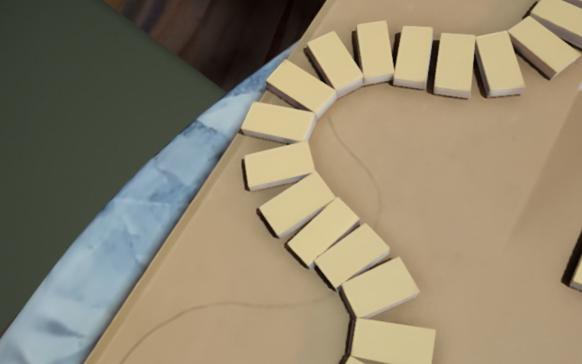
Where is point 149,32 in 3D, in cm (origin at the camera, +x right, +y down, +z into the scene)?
(-26.7, -28.2, 127.5)

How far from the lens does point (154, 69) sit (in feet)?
2.36

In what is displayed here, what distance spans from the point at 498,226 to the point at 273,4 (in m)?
1.18

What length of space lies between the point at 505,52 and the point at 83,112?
22.66 inches

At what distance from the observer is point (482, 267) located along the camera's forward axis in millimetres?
173

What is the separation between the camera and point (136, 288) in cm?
18.4

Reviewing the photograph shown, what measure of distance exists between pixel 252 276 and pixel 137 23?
3.882 ft

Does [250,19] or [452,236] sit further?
[250,19]

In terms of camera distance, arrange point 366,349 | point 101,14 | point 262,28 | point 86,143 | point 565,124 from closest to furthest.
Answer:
point 366,349
point 565,124
point 86,143
point 101,14
point 262,28

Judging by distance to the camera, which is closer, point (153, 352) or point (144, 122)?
point (153, 352)

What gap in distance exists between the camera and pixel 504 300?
0.17 meters

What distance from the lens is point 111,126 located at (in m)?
0.69

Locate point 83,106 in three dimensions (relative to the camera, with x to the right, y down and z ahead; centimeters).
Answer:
(-21.5, -7.9, 70.0)

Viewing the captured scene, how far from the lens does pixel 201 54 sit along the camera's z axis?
125.6 centimetres

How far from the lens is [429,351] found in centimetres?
16.1

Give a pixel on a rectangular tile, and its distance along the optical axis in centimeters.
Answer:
(378, 54), 19.9 centimeters

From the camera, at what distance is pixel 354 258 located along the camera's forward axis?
0.568ft
